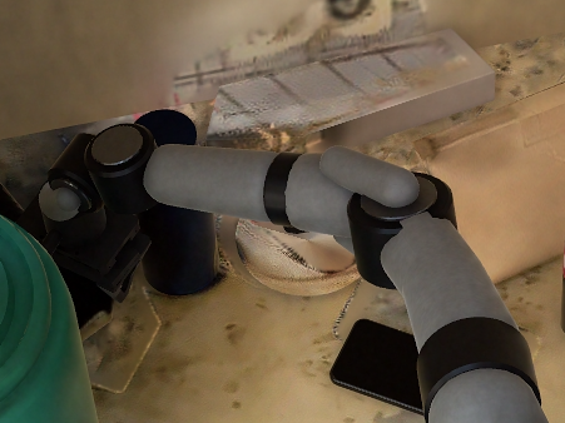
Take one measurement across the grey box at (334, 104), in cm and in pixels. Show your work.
Real size: about 30.2 cm
Edge pixels: (205, 137), (489, 65)
Size in pixels = sqrt((489 - 205)^2 + (137 - 65)^2) = 293 px
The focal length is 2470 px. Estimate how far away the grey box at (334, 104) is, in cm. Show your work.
Depth = focal length * real size / size in pixels = 2470 * 30.2 / 293 = 254.6 cm
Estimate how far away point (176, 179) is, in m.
2.129
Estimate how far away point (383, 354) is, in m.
2.387
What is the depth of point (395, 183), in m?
2.002
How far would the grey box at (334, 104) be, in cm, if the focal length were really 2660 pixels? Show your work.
Depth = focal length * real size / size in pixels = 2660 * 30.2 / 293 = 274.2 cm
